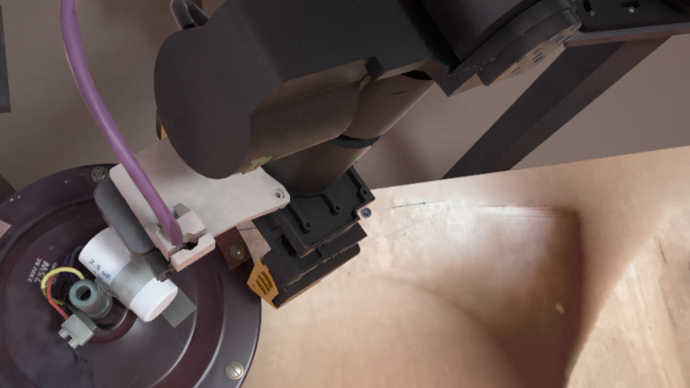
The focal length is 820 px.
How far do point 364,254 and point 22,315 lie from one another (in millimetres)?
225

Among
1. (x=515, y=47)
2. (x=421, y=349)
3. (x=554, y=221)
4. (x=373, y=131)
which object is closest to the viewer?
(x=515, y=47)

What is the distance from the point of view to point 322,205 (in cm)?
42.4

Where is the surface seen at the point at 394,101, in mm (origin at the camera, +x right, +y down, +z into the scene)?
(21, -40, 353)

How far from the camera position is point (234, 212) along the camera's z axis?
15.11 inches

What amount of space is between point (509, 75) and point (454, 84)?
21 mm

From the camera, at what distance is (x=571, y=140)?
4.914ft

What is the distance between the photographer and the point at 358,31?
11.98 inches

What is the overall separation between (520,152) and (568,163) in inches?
16.64

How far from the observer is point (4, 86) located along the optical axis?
0.555m

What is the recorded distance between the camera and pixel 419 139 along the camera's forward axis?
1.457 meters

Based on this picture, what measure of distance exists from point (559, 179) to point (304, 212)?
10.27 inches

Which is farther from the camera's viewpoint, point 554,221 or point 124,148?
point 554,221

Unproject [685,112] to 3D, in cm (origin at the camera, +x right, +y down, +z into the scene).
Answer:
(64.0, -15.3, 154.4)

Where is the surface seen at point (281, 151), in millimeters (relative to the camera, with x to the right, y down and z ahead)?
(-24, -16, 312)

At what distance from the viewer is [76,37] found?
1.050 ft

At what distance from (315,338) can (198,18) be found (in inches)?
10.55

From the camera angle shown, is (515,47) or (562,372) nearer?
(515,47)

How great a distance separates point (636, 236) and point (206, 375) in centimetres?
32.7

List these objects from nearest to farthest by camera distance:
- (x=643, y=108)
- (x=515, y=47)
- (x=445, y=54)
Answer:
1. (x=515, y=47)
2. (x=445, y=54)
3. (x=643, y=108)

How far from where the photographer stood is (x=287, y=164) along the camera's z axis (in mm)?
396

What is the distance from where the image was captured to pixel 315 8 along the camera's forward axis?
297 millimetres

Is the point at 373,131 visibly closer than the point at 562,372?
Yes
